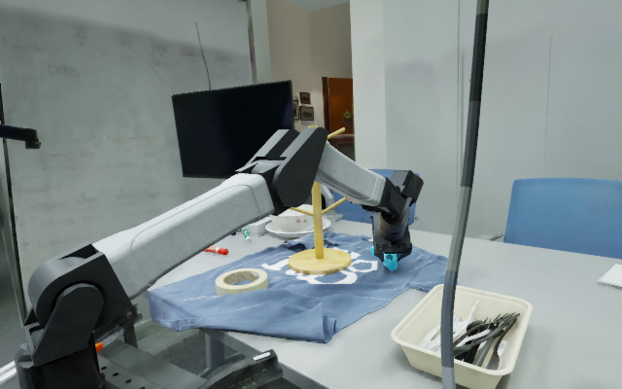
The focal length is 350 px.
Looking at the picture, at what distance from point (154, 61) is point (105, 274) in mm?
1691

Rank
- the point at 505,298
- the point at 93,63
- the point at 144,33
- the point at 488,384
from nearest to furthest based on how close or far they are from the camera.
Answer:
the point at 488,384 → the point at 505,298 → the point at 93,63 → the point at 144,33

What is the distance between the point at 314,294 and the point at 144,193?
133.0 centimetres

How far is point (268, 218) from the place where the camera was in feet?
4.287

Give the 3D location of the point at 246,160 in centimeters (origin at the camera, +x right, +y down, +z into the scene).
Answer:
(-26.4, -13.7, 142.5)

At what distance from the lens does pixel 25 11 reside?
134.7 cm

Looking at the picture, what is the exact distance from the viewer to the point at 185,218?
1.266 feet

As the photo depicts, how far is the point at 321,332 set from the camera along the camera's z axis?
1.806ft

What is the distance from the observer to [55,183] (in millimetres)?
1459

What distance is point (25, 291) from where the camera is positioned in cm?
139.0

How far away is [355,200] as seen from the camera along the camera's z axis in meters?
0.630

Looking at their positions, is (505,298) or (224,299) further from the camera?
(224,299)

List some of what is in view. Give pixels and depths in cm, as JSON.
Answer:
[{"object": "wooden mug tree", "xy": [299, 263], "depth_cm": 87.7}, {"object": "masking tape", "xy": [259, 278], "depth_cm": 76.2}]

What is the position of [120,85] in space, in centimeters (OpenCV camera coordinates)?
(-88.7, -50.8, 162.2)

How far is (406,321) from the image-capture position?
0.524 m

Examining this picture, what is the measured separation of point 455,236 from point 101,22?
188.4cm

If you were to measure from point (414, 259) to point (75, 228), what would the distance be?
1438mm

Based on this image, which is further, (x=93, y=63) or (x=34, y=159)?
(x=93, y=63)
